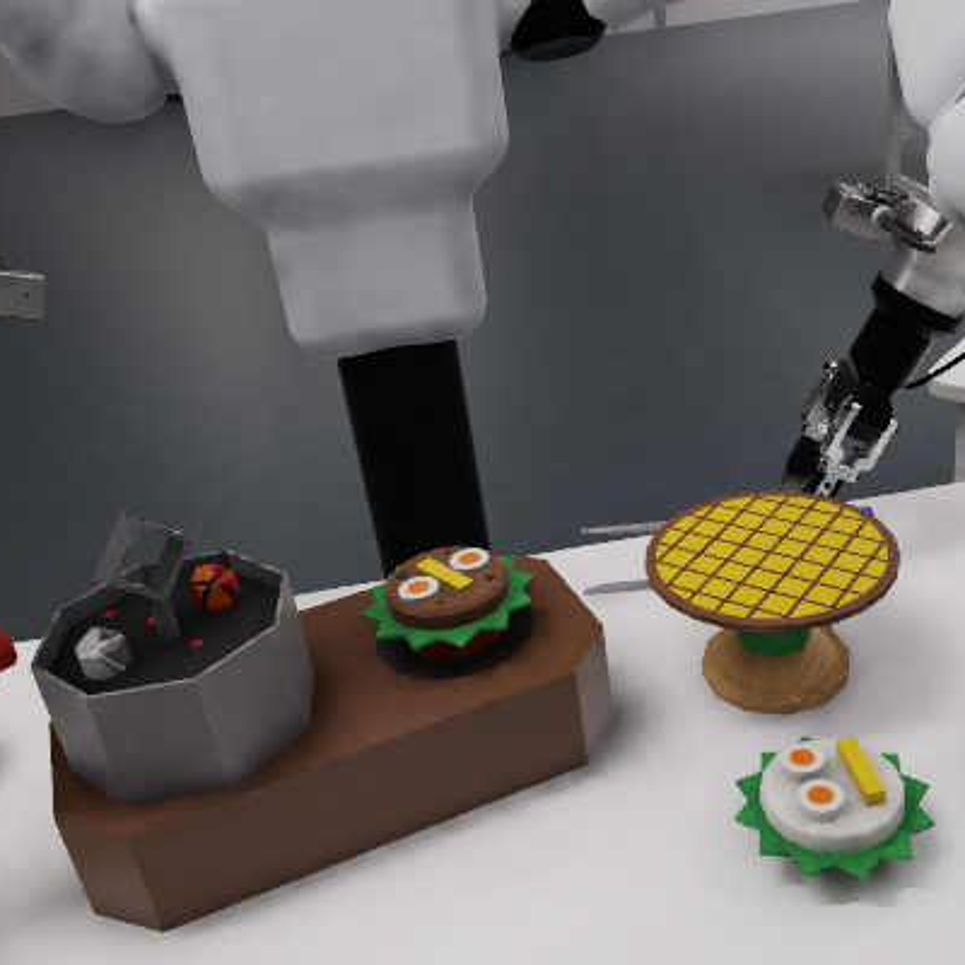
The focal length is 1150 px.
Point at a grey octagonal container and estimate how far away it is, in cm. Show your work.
Position in the image: (150, 737)
Opposite edges: (48, 625), (308, 729)
Size in the image = sqrt((308 - 48)**2 + (729 - 625)**2) = 280 px
Real size ~ 15.7 cm
Distance from the camera = focal length * real size / size in the image = 1150 * 15.7 / 280 = 64.5 cm
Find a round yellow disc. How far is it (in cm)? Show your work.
Position in the image: (773, 585)
Opposite edges: (644, 560), (899, 560)
Size in the image = 899 - 644 = 255 px
Real size ~ 15.9 cm
Distance from the camera = focal length * real size / size in the image = 1150 * 15.9 / 255 = 71.7 cm
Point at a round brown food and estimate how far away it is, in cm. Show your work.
Position in the image: (464, 577)
Opposite edges: (374, 604), (523, 589)
Size in the image = sqrt((523 - 374)**2 + (604 - 589)**2) = 150 px
Real size ~ 9.3 cm
Distance from the camera = focal length * real size / size in the image = 1150 * 9.3 / 150 = 71.3 cm
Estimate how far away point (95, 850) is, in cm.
61.0
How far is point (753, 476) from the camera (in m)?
2.520
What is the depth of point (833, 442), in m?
0.822
